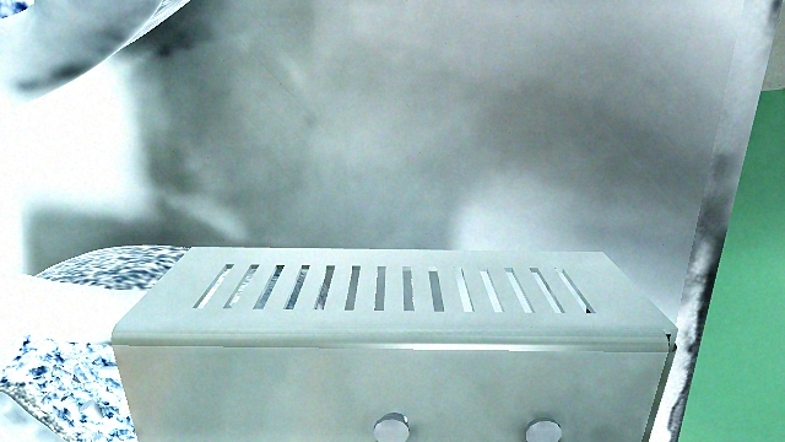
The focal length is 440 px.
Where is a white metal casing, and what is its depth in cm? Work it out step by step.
Position in the image: (580, 372)
Endpoints: (111, 344), (675, 344)
Apparent size = 675 − 111 = 564 px
Actual size ≈ 7.9 cm
Distance from the camera = focal length × actual size / apparent size = 440 × 7.9 / 564 = 6.2 cm
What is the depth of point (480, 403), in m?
0.065
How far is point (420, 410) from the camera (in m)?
0.066
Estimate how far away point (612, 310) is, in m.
0.067
